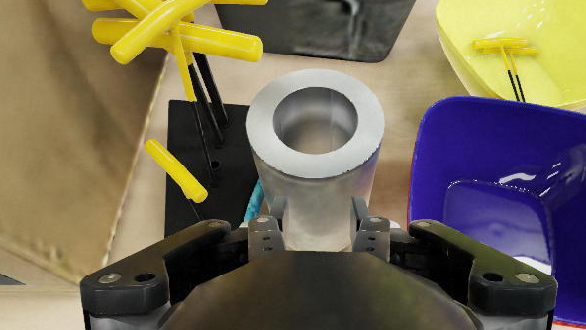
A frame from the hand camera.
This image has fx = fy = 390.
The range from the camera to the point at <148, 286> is 11.2 centimeters.
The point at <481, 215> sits 38.4 centimeters from the camera.
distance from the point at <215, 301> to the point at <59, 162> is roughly 31.9 centimeters
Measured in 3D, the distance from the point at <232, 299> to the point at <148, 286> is 5.9 centimeters.
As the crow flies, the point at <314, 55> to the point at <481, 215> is 29.6 centimeters.
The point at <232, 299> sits 6.3 centimeters from the camera.
